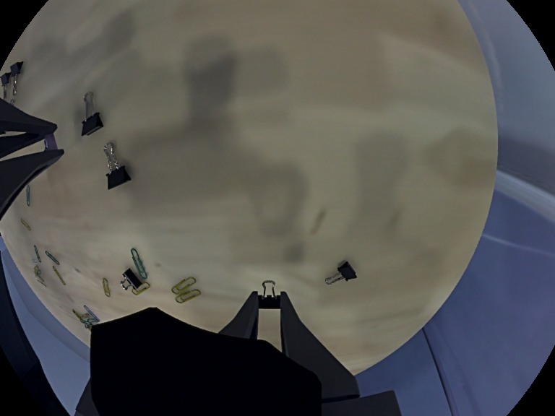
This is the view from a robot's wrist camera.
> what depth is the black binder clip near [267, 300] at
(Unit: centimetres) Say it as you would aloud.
Twelve centimetres.
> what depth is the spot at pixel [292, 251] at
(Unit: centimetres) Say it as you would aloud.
Fifteen centimetres.
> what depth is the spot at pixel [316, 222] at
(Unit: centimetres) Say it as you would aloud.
Fourteen centimetres.
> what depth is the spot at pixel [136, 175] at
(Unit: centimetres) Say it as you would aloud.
Twelve centimetres.
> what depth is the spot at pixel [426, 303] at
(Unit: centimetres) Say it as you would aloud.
Eighteen centimetres.
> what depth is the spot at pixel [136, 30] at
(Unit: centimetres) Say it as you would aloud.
Eight centimetres.
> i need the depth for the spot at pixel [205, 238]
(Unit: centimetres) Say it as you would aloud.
Fourteen centimetres.
